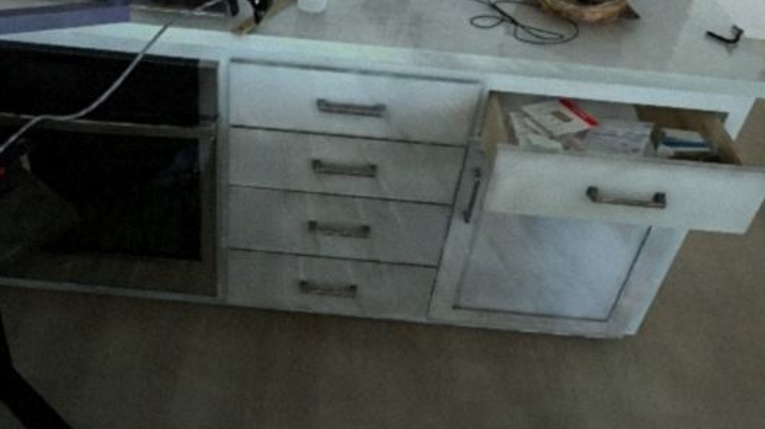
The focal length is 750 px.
Need to know how long the drawer at <329, 294> is before moving on. -> About 53 centimetres
How far is the drawer at <329, 294> from me, looking through this camera? -> About 193 centimetres
